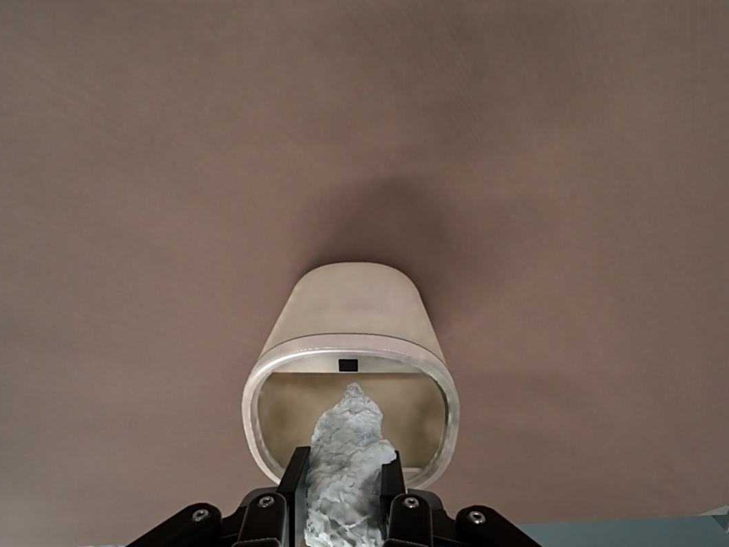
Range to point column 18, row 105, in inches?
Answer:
~9.4 in.
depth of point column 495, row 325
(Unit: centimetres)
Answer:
~32.2 cm.
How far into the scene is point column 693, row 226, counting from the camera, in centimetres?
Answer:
~28.2 cm.
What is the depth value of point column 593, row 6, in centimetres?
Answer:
~21.9 cm.
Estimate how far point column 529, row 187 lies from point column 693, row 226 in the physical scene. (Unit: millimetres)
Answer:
~144 mm.
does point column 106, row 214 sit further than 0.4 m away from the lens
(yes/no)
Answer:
No.
